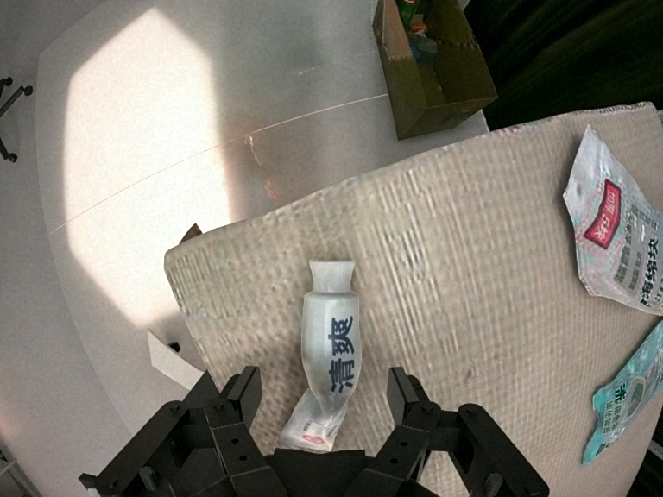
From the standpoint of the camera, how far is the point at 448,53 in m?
0.745

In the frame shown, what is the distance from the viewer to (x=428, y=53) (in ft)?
2.606

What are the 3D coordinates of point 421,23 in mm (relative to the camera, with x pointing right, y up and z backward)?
(308, 767, -780)

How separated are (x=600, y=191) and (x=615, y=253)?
0.054 meters

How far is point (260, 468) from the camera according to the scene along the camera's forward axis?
6.8 cm

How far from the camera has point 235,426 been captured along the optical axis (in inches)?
3.43

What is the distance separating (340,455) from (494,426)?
0.058 meters

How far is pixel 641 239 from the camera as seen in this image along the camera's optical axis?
15.6cm

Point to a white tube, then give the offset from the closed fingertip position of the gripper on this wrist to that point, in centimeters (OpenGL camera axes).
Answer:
(312, 413), offset (-0.8, -3.6, -2.5)

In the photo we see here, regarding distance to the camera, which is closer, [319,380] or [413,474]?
[413,474]

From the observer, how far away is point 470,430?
87mm

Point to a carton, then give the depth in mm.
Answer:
[430, 100], 887 mm

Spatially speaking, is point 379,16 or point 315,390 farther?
point 379,16

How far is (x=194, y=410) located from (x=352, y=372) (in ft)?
0.327

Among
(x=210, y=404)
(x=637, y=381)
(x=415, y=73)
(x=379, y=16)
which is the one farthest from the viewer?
(x=379, y=16)

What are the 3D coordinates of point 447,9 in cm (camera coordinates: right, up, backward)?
(34.3, 70.6, -63.3)

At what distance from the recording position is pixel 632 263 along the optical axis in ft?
0.527

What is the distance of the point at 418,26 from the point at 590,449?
1.160 meters

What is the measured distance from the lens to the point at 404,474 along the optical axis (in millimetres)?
65
